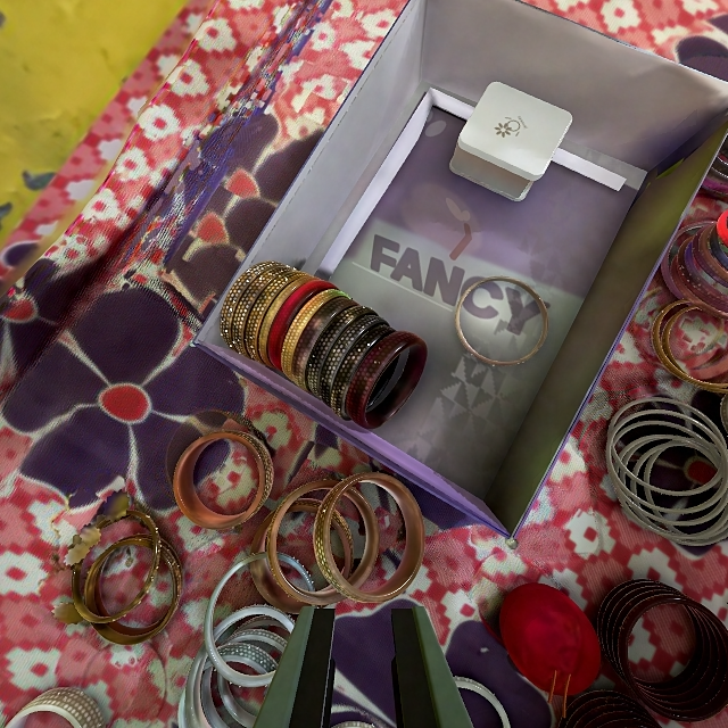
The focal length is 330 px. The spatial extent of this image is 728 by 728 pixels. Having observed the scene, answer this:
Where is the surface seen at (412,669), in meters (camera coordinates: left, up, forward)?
(-0.014, -0.086, 0.093)

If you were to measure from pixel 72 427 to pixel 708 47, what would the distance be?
1.924 feet

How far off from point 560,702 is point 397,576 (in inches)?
5.36

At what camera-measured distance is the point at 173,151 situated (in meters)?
0.279

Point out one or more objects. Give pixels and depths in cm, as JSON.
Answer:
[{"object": "single thin bangle", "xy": [457, 320], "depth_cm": 24.0}, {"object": "red rounded ball", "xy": [551, 655], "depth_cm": 18.2}]

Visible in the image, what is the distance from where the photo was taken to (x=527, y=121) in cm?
23.1

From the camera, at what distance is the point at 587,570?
22.2 centimetres

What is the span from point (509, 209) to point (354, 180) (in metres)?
0.122

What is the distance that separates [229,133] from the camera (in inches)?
11.01

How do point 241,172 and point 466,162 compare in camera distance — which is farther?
point 241,172

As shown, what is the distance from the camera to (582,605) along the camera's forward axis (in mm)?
220

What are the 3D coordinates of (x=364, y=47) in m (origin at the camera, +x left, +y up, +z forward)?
(0.000, 0.272, 0.285)

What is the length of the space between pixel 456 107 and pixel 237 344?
0.831 feet

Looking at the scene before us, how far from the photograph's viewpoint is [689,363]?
0.237m

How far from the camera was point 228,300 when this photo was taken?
0.617 ft

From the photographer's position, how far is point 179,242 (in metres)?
0.268

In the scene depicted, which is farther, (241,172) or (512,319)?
(241,172)
